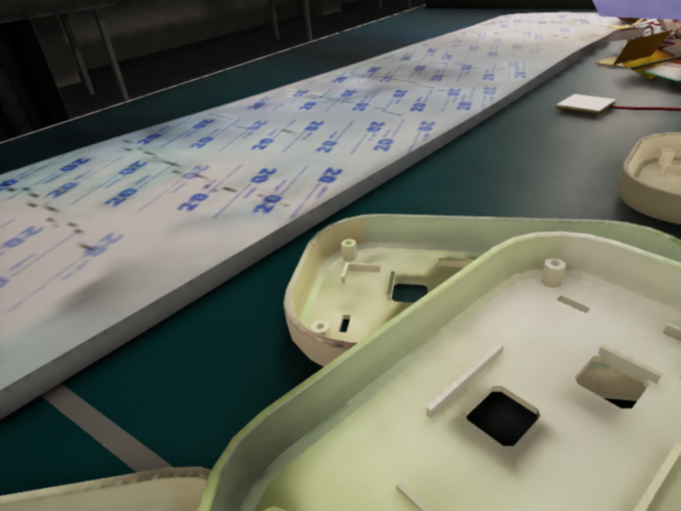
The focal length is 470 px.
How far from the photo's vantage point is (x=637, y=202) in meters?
0.147

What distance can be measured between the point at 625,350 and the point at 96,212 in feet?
0.541

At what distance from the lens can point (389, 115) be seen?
0.764ft

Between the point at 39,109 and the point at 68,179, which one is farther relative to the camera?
the point at 39,109

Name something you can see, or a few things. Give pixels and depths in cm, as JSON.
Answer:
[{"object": "white printed slab", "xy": [119, 218], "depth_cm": 16.3}, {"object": "white square block", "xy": [579, 102], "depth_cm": 23.5}]

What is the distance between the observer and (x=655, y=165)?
0.175 meters

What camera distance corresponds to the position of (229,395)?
104 millimetres

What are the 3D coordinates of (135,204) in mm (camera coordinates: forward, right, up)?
(171, -74, 18)

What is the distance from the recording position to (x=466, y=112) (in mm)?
230

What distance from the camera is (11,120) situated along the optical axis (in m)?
0.418

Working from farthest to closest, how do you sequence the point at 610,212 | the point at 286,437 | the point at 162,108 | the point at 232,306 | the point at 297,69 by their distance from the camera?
the point at 297,69 > the point at 162,108 > the point at 610,212 > the point at 232,306 > the point at 286,437

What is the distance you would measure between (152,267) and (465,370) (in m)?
0.093

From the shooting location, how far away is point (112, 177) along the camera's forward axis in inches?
7.60

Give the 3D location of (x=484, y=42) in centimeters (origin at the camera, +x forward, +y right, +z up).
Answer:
(36.0, 11.0, 16.3)

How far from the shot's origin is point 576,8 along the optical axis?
1.617ft

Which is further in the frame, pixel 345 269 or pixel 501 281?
pixel 345 269

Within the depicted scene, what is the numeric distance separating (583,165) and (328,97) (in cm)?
14.3

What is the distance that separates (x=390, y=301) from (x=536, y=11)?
517 mm
